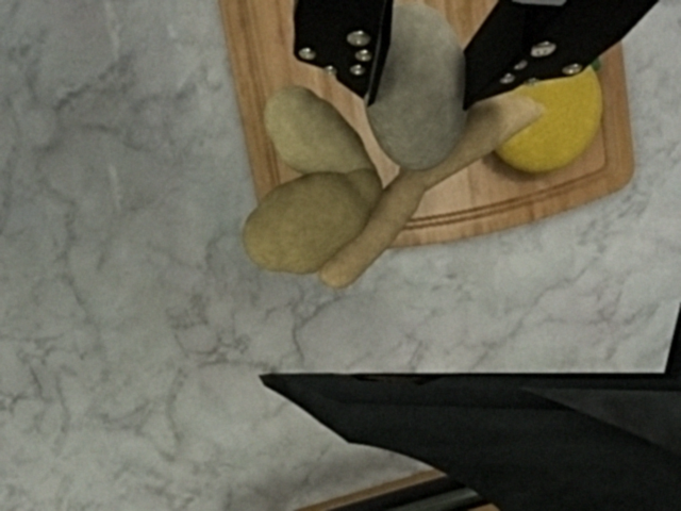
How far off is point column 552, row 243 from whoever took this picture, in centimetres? around 29.3 centimetres
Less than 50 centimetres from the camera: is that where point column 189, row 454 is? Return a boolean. true
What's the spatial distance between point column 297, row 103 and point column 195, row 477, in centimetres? around 34.3 centimetres
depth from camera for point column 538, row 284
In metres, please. around 0.296 metres
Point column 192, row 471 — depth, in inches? around 12.6 inches
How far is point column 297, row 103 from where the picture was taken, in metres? around 0.131 metres
